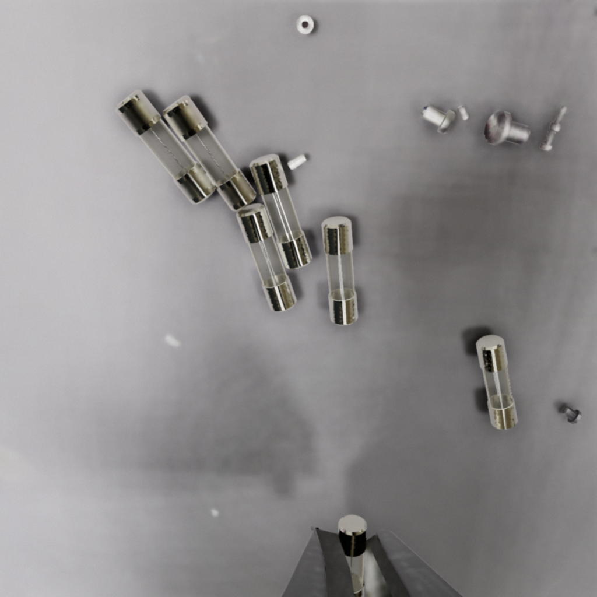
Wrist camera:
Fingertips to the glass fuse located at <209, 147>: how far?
approximately 7.0 cm
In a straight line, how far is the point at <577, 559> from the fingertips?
approximately 6.9 cm
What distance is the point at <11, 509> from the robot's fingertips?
approximately 8.0 cm
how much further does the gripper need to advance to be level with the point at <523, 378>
approximately 2.4 cm
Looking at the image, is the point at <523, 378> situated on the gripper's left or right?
right
